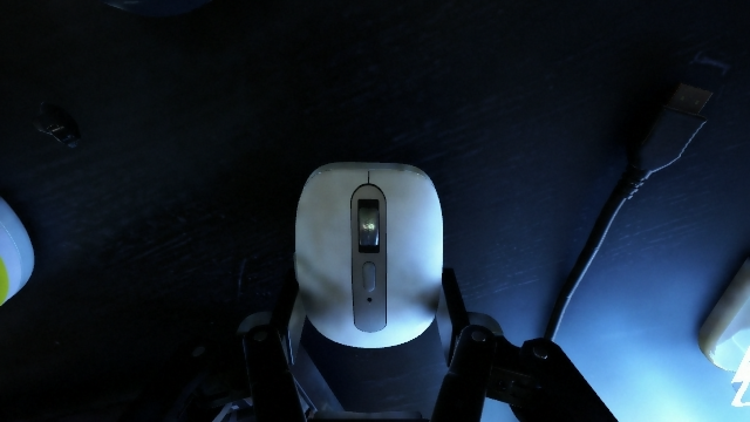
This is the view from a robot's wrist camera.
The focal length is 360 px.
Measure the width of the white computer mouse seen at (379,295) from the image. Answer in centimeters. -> Around 5.8 centimeters, I'd say.
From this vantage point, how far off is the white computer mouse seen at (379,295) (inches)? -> About 5.3 inches from the camera.
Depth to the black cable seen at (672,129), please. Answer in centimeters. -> The black cable seen at (672,129) sits about 13.8 centimeters away.
